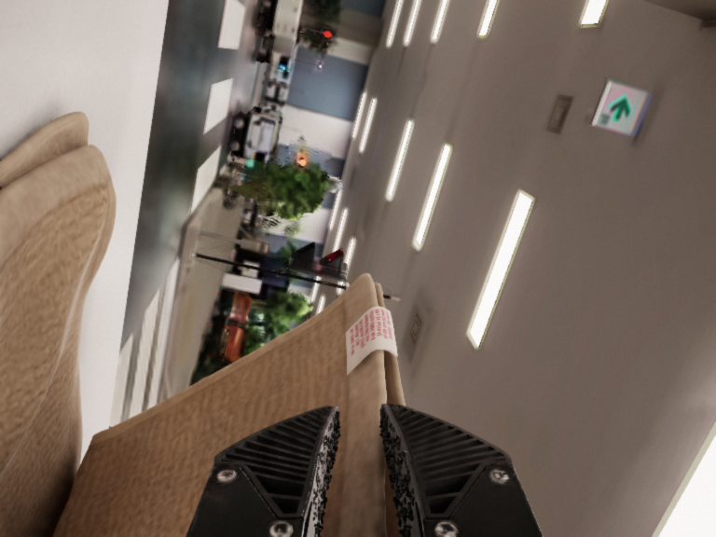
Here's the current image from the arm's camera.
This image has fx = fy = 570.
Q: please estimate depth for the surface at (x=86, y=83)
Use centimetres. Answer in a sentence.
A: The estimated depth of the surface at (x=86, y=83) from the camera is 25.9 centimetres.
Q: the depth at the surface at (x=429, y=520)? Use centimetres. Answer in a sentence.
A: In this image, the depth of the surface at (x=429, y=520) is roughly 12.4 centimetres.
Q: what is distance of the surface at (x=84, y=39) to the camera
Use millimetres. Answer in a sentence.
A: From where the picture was taken, the surface at (x=84, y=39) is about 246 millimetres away.
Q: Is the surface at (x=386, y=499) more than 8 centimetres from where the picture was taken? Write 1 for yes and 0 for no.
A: 1
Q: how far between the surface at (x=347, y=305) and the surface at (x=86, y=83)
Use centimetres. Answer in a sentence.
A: In the real scene, the surface at (x=347, y=305) and the surface at (x=86, y=83) are separated by 15.7 centimetres, point to point.
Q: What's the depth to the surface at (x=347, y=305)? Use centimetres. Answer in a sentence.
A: Measured from the camera, the surface at (x=347, y=305) is 27.0 centimetres away.
